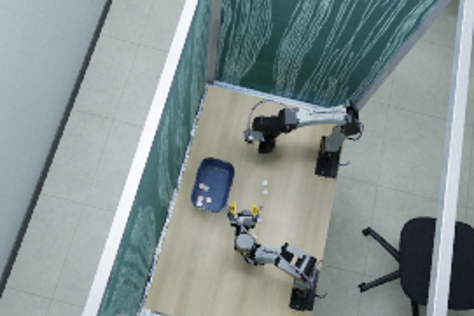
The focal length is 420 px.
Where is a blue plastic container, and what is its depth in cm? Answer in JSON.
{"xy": [216, 180], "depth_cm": 194.9}
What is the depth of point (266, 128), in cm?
162.6
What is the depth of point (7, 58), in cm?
197.1
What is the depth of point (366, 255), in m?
2.658
